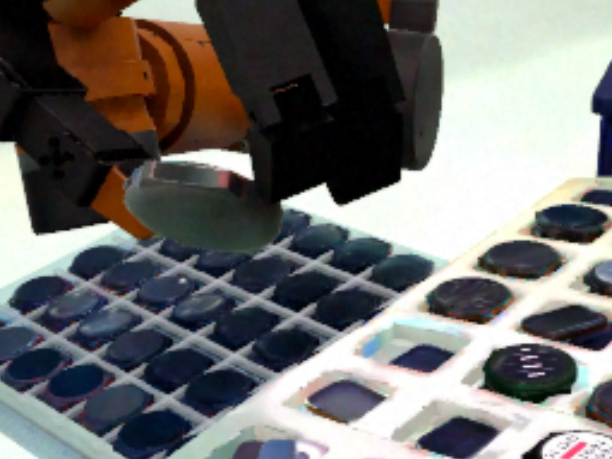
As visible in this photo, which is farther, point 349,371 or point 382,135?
point 349,371

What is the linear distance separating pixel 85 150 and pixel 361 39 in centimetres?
11.5

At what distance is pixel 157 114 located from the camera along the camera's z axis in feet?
2.53

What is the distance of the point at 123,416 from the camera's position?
1058 millimetres

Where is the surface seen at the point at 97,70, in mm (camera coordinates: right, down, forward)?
(-110, -83, 701)

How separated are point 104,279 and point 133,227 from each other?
2.591 ft

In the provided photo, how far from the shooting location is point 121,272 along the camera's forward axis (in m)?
1.27

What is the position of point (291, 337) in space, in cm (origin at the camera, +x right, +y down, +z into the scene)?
(-1.2, 9.1, 112.3)

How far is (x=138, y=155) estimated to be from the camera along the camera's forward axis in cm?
51.4

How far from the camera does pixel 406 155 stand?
3.021 ft

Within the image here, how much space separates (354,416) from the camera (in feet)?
2.56

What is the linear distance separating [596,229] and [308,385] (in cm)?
29.1

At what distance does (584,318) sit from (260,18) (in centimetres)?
49.8

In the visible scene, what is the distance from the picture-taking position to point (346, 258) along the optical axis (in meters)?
1.23

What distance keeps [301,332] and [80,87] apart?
0.62m

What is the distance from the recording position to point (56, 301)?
1.24 metres

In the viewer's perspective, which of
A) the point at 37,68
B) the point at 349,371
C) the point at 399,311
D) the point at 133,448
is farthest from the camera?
the point at 133,448

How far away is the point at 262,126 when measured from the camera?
0.41 meters

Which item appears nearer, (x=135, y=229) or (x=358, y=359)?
(x=135, y=229)

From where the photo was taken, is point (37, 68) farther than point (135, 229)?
Yes

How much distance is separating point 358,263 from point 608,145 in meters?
1.02

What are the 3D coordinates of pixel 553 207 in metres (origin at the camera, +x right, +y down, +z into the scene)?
(0.188, -0.016, 1.021)

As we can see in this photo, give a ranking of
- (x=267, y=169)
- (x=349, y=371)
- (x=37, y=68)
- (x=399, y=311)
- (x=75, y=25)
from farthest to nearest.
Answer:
(x=399, y=311)
(x=349, y=371)
(x=75, y=25)
(x=37, y=68)
(x=267, y=169)
